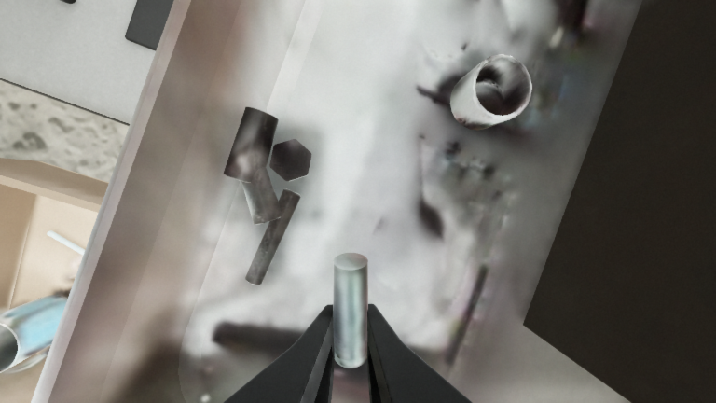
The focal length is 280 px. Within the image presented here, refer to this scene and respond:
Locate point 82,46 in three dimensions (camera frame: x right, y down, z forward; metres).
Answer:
(-0.477, -0.269, 0.477)

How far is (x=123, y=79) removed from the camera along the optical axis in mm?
486

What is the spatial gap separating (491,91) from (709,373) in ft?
0.38

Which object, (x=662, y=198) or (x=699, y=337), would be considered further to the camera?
(x=662, y=198)

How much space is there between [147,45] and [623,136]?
2.133ft

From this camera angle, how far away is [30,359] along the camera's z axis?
654 millimetres

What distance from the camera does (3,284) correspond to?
2.081ft

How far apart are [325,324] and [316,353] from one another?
1.8 cm

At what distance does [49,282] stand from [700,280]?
1.05 meters

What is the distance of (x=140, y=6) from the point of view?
477mm

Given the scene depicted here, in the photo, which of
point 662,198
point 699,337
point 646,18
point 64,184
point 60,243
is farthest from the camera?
point 60,243

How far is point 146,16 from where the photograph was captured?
478 millimetres

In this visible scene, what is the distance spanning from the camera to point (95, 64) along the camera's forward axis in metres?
0.48

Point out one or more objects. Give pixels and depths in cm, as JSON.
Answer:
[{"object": "small metal ring", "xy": [489, 103], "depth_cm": 13.0}, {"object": "small silver cylinder", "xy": [343, 290], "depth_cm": 9.1}]

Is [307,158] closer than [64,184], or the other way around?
[307,158]

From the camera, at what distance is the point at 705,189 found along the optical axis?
8.8 centimetres

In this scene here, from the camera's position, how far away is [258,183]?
0.11 meters

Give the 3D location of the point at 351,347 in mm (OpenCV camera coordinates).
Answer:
(-2, 51, 97)
